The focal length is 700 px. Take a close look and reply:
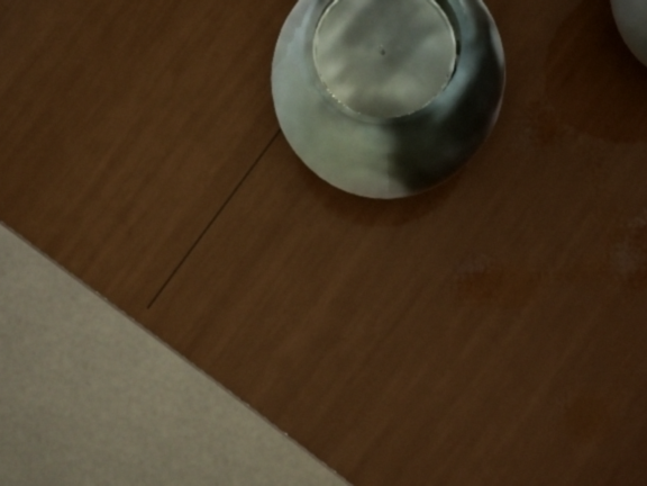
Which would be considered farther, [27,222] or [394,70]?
[27,222]

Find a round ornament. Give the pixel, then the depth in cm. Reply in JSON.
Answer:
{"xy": [389, 57], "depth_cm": 18.2}

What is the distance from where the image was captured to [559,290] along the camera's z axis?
22.6 cm

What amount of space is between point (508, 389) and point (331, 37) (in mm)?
122

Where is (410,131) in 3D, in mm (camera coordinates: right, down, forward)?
(22, -29, 179)

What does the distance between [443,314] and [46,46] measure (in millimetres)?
167

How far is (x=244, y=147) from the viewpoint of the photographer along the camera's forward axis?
0.780ft

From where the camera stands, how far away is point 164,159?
0.239 meters

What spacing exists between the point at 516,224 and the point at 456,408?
0.205 feet

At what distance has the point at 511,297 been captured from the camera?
22.7cm

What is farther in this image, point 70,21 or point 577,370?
point 70,21

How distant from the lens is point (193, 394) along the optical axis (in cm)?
103.0

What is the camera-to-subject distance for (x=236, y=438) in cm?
101.9

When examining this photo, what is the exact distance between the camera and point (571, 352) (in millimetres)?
224

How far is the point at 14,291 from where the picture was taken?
1.066 metres

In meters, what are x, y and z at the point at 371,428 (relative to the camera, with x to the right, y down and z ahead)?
(0.015, 0.059, 0.224)

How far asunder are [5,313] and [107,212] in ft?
3.059

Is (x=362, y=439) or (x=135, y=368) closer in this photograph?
(x=362, y=439)
